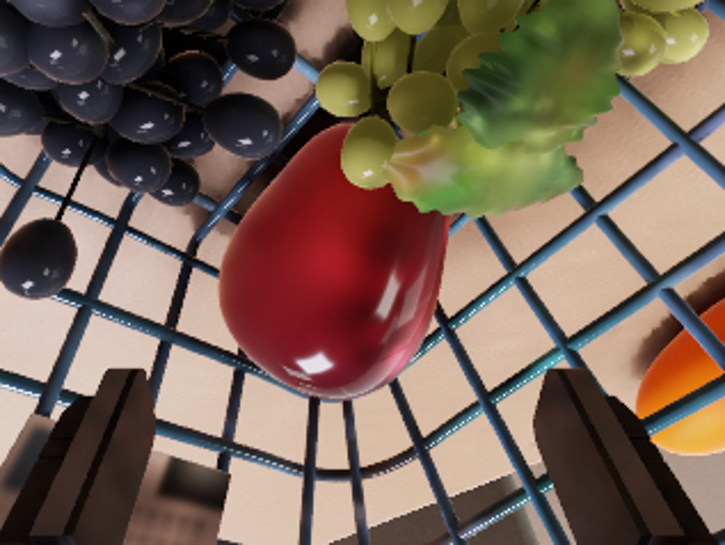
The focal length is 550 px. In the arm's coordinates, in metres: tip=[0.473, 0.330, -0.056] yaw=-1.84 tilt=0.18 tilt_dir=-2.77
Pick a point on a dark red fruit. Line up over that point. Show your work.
Dark red fruit: at (339, 307)
Where the gripper would land: (328, 283)
Error right in the image ≈ 0.004 m
Error up in the image ≈ -0.005 m
Image right, in the arm's axes = (cos(yaw), sin(yaw)) = (cos(-1.84), sin(-1.84)) = (-0.266, -0.964)
Image up, in the arm's axes = (-sin(yaw), cos(yaw)) = (0.964, -0.266)
Move = error right × image right + error up × image up = 0.004 × (-0.266, -0.964) + (-0.005) × (0.964, -0.266) = (-0.006, -0.003) m
New position = tip + move = (0.473, 0.330) + (-0.006, -0.003) = (0.467, 0.327) m
Length of the move = √((-0.006)² + (-0.003)²) = 0.007 m
Lined up to begin with (within 0.02 m)? 0.007 < 0.02, so yes
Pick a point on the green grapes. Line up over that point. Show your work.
Green grapes: at (504, 145)
Where the gripper would land: (328, 283)
Error right in the image ≈ 0.041 m
Error up in the image ≈ 0.040 m
Image right, in the arm's axes = (cos(yaw), sin(yaw)) = (cos(-1.84), sin(-1.84)) = (-0.266, -0.964)
Image up, in the arm's axes = (-sin(yaw), cos(yaw)) = (0.964, -0.266)
Move = error right × image right + error up × image up = 0.041 × (-0.266, -0.964) + 0.040 × (0.964, -0.266) = (0.028, -0.050) m
New position = tip + move = (0.473, 0.330) + (0.028, -0.050) = (0.501, 0.280) m
Length of the move = √(0.028² + (-0.050)²) = 0.057 m
Lined up to begin with (within 0.02 m)? 0.057 ≥ 0.02, so no
